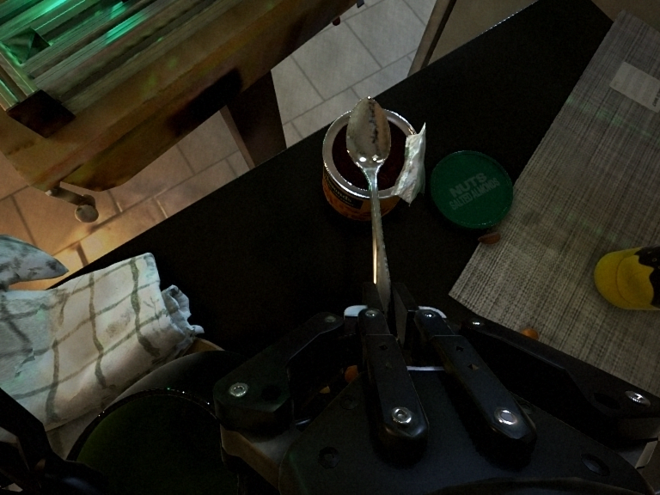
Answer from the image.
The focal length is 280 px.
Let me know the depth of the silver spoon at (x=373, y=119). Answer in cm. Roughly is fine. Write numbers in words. twenty-one centimetres
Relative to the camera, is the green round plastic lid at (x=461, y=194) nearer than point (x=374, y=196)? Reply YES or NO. NO
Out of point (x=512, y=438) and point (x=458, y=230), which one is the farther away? point (x=458, y=230)
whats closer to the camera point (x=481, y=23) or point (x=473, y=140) point (x=473, y=140)
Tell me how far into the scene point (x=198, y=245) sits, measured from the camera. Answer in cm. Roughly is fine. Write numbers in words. twenty-seven centimetres
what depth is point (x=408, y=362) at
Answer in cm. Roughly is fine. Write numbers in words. twenty-six centimetres
